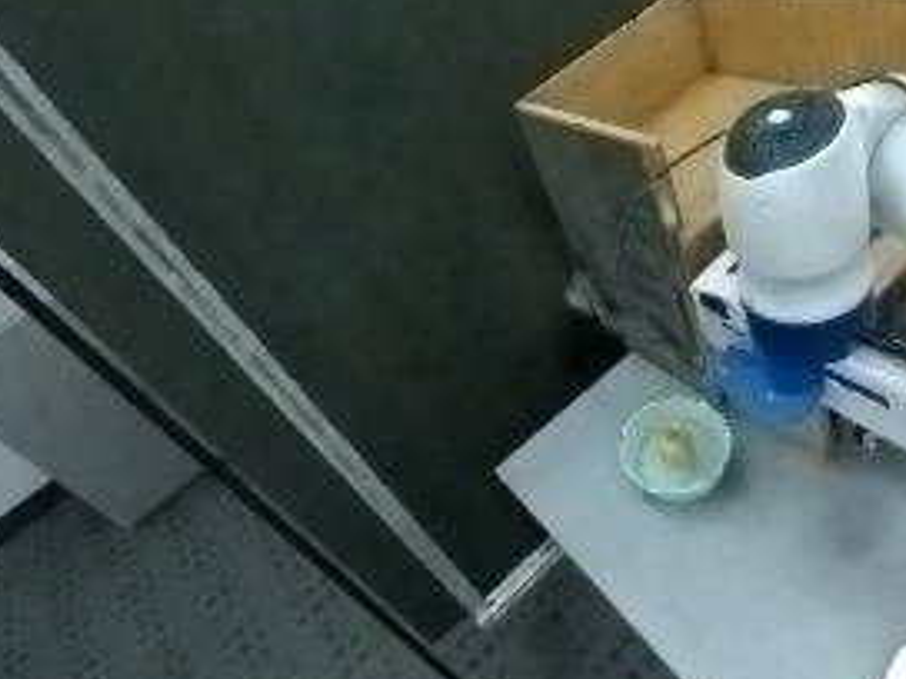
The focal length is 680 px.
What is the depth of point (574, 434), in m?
0.917
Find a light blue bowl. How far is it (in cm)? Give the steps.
Position in the image: (647, 464)
Edge pixels: (620, 449), (728, 449)
Size in pixels = 728 - 620 = 108 px
Physical size ≈ 12.6 cm
Depth = focal length * physical size / size in pixels = 680 * 12.6 / 108 = 79.3 cm
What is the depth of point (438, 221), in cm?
92.6
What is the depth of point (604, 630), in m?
1.559
